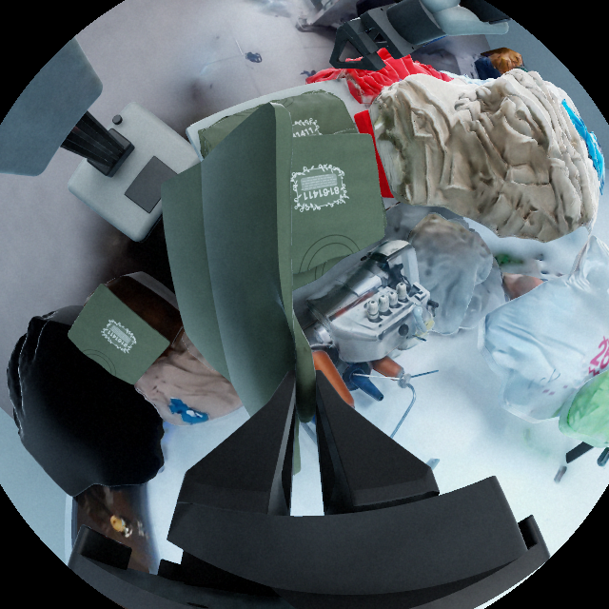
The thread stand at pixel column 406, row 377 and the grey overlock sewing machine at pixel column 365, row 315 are 18.1 cm apart.
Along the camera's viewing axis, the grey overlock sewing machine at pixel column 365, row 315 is 52.9 cm out.
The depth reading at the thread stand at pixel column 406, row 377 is 52.3 cm.
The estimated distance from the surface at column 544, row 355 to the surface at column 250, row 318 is 47.9 cm.
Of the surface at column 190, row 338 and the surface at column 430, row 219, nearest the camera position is the surface at column 190, row 338.
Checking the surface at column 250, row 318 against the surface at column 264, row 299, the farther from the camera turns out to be the surface at column 250, row 318.
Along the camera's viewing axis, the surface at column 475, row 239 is 70.5 cm out.
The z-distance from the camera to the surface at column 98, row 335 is 55.0 cm.
